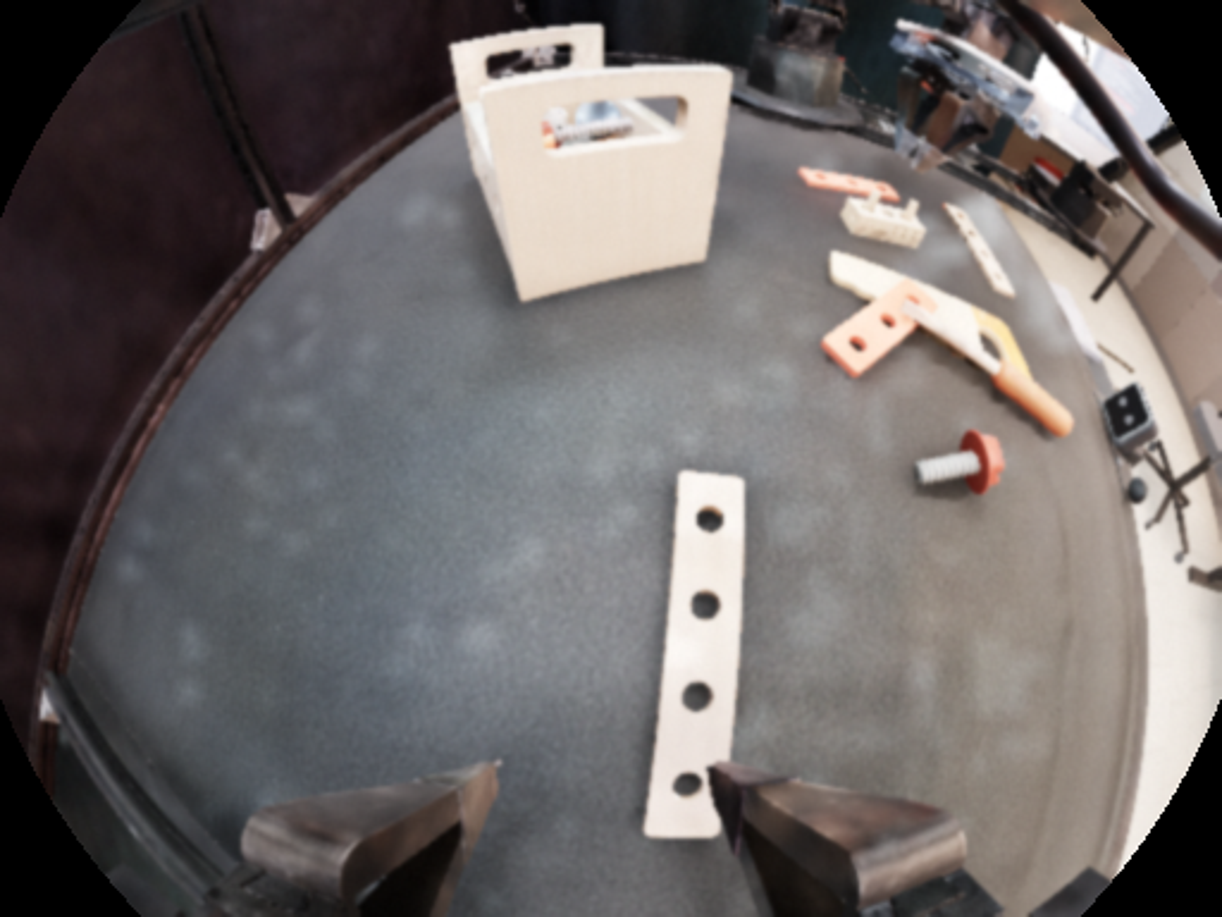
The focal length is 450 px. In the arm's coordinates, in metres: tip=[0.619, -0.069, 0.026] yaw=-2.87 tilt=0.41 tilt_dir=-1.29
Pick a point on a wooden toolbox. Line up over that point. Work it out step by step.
Wooden toolbox: pixel (643, 225)
Spot straight below the gripper: (605, 753)
Offset right in the picture ≈ 0.019 m
Offset up in the picture ≈ 0.255 m
Picture right, in the arm's axes = (cos(yaw), sin(yaw)) = (cos(-2.87), sin(-2.87)) = (-0.963, -0.268)
Picture up, in the arm's axes = (-sin(yaw), cos(yaw)) = (0.268, -0.963)
Move = offset right × picture right + offset up × picture up = 0.019 × (-0.963, -0.268) + 0.255 × (0.268, -0.963) = (0.050, -0.251) m
Goal = tip + move = (0.619, -0.069) + (0.050, -0.251) = (0.669, -0.320) m
Distance to move = √(0.050² + (-0.251)²) = 0.256 m
Lined up before the move (within 0.02 m)? 0.256 ≥ 0.02, so no
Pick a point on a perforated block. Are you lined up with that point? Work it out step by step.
Perforated block: pixel (865, 333)
Spot straight below the gripper: (605, 753)
Offset right in the picture ≈ 0.153 m
Offset up in the picture ≈ 0.206 m
Picture right, in the arm's axes = (cos(yaw), sin(yaw)) = (cos(-2.87), sin(-2.87)) = (-0.963, -0.268)
Picture up, in the arm's axes = (-sin(yaw), cos(yaw)) = (0.268, -0.963)
Move = offset right × picture right + offset up × picture up = 0.153 × (-0.963, -0.268) + 0.206 × (0.268, -0.963) = (-0.092, -0.239) m
Goal = tip + move = (0.619, -0.069) + (-0.092, -0.239) = (0.527, -0.308) m
Distance to move = √((-0.092)² + (-0.239)²) = 0.256 m
Lined up (within 0.02 m)? 0.256 ≥ 0.02, so no
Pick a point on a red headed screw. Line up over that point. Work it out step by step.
Red headed screw: pixel (977, 464)
Spot straight below the gripper: (605, 753)
Offset right in the picture ≈ 0.189 m
Offset up in the picture ≈ 0.110 m
Picture right, in the arm's axes = (cos(yaw), sin(yaw)) = (cos(-2.87), sin(-2.87)) = (-0.963, -0.268)
Picture up, in the arm's axes = (-sin(yaw), cos(yaw)) = (0.268, -0.963)
Move = offset right × picture right + offset up × picture up = 0.189 × (-0.963, -0.268) + 0.110 × (0.268, -0.963) = (-0.153, -0.157) m
Goal = tip + move = (0.619, -0.069) + (-0.153, -0.157) = (0.466, -0.226) m
Distance to move = √((-0.153)² + (-0.157)²) = 0.219 m
Lined up before the move (within 0.02 m)? 0.219 ≥ 0.02, so no
